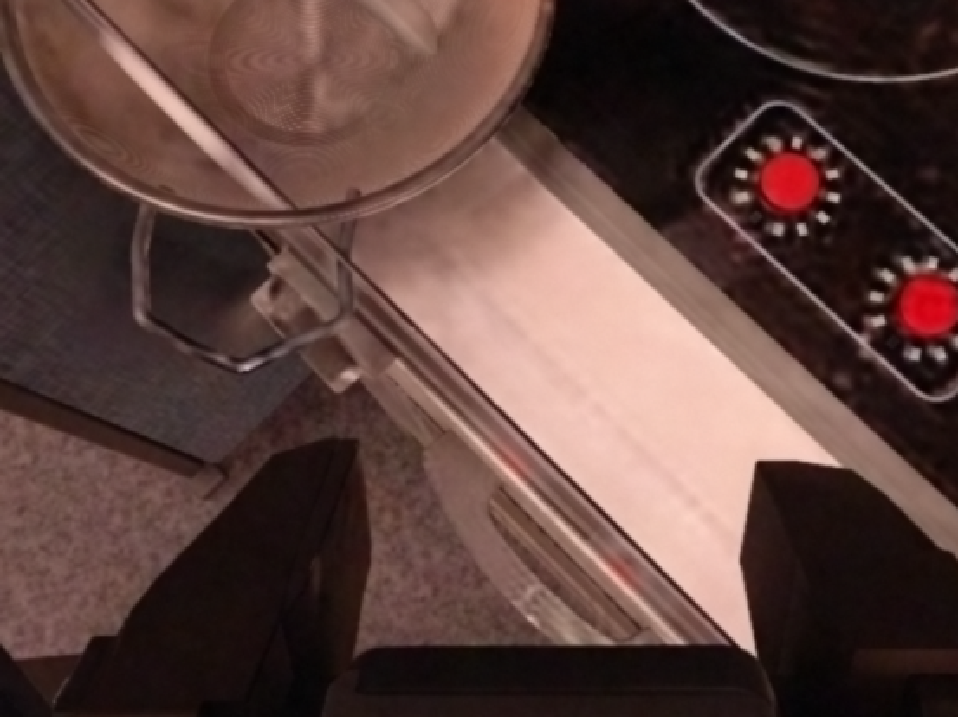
(1) How far are the fingers' ends from the spot at pixel column 529, row 4? (in millimetres) Number only.
Solution: 101
